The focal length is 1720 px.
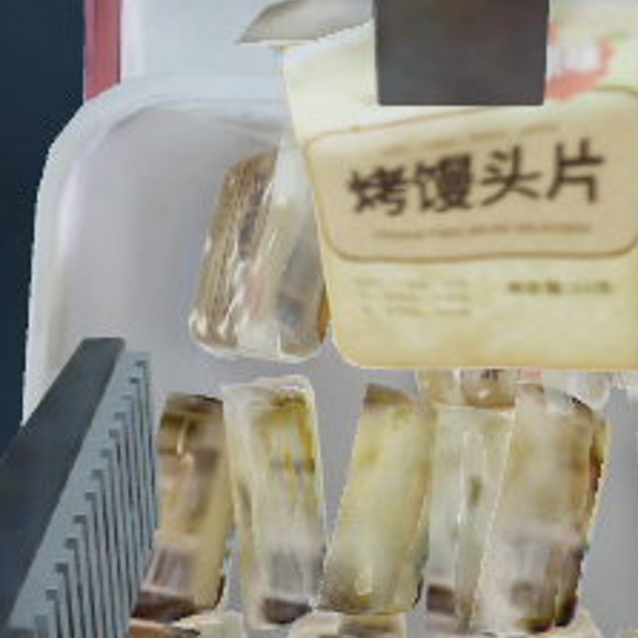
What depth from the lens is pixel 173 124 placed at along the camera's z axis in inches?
16.55

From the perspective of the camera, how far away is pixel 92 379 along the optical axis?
0.186m

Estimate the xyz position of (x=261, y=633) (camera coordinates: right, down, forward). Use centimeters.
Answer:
(-1.5, 8.6, 47.8)

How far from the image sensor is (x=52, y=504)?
0.163 m

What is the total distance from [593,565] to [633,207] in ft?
0.781

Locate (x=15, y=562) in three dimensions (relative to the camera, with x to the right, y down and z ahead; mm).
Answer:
(-26, 21, 153)

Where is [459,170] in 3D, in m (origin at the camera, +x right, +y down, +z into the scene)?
(0.021, -0.022, 0.254)

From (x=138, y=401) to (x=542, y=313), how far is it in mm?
97

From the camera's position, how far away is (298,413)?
0.407 meters

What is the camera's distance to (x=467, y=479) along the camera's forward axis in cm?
41.0

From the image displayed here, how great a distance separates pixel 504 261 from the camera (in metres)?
0.264

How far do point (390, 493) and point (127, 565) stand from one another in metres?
0.235

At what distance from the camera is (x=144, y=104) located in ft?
1.324

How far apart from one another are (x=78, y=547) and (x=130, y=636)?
262mm

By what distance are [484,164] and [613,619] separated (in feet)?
0.817

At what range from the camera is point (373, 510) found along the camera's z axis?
41.5cm

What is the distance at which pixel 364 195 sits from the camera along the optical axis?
26.2 cm

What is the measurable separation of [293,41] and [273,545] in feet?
0.644
